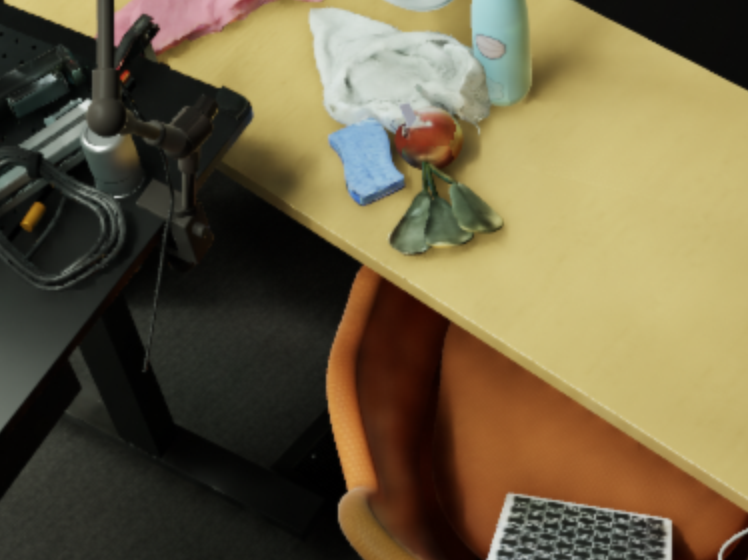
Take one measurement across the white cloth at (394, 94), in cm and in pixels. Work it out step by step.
Real span ≈ 12.3 cm
Endpoints: (389, 129), (405, 32)
Span in the image = √((405 - 389)² + (129 - 32)²) = 98 px
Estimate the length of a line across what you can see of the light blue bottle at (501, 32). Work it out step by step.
Real span ≈ 6.8 cm
Endpoints: (472, 35), (529, 31)
Span in the image = √((529 - 472)² + (35 - 31)²) = 57 px
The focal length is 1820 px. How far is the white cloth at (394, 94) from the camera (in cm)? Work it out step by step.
Depth = focal length · real span / span in the image = 1820 · 12.3 / 98 = 228.4 cm
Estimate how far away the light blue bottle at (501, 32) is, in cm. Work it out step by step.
Depth = focal length · real span / span in the image = 1820 · 6.8 / 57 = 217.1 cm
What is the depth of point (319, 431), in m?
2.856
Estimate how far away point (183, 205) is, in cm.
196.2
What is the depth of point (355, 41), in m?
2.280
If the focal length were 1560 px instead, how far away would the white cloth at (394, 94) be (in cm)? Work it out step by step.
Depth = focal length · real span / span in the image = 1560 · 12.3 / 98 = 195.8 cm
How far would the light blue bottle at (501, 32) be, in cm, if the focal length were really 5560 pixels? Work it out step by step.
Depth = focal length · real span / span in the image = 5560 · 6.8 / 57 = 663.3 cm
